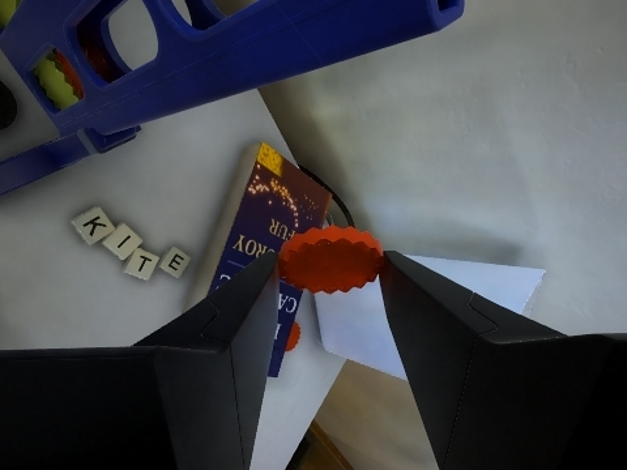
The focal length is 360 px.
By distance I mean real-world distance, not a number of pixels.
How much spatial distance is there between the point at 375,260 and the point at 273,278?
0.105 ft

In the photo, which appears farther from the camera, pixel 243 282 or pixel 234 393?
pixel 243 282

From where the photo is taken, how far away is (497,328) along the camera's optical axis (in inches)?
2.44

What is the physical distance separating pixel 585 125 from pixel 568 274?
0.152 metres

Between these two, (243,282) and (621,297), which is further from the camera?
(621,297)

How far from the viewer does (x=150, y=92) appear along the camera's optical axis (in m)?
0.115

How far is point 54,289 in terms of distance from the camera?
230mm

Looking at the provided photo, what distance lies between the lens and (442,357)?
71 millimetres

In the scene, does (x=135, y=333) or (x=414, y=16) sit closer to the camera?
(x=414, y=16)

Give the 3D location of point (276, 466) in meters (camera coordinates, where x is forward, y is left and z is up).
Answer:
(0.386, 0.039, -0.248)

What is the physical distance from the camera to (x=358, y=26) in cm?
6.4

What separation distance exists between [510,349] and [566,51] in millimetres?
262

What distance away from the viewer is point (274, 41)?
0.249 ft

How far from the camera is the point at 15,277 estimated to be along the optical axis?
8.47 inches

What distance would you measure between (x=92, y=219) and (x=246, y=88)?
19.7cm

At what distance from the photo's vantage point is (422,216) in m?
0.392

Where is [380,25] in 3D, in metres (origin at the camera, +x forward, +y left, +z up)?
(0.061, -0.012, 0.036)
